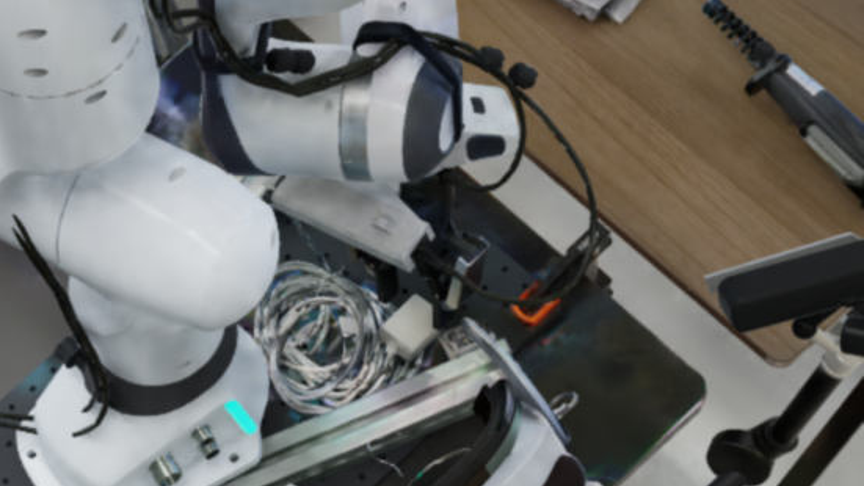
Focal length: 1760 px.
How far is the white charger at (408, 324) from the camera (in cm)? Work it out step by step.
Actual span ≈ 4.0 cm
Opposite edges: (396, 312), (428, 344)
Apparent span = √((428 - 396)² + (344 - 312)²) = 45 px
Distance from the camera = focal length · actual span / apparent span = 1760 · 4.0 / 45 = 156.4 cm
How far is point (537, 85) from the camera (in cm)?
173.0
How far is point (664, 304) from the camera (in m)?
2.397
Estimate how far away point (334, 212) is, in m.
1.370
